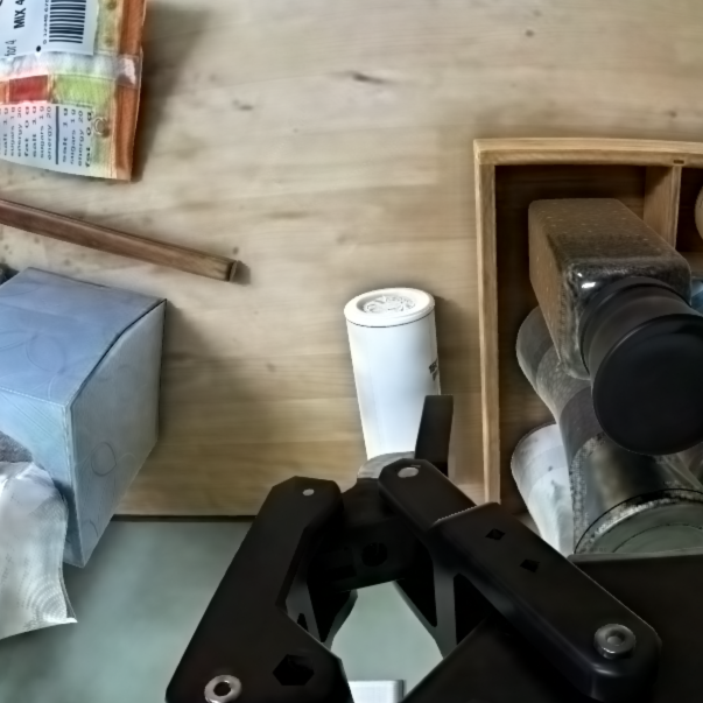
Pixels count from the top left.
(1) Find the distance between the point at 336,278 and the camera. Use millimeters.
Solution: 373 millimeters
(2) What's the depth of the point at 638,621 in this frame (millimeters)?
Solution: 66 millimeters
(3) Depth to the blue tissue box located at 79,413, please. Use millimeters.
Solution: 295 millimeters
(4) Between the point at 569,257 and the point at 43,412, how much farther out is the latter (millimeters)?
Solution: 46 millimeters
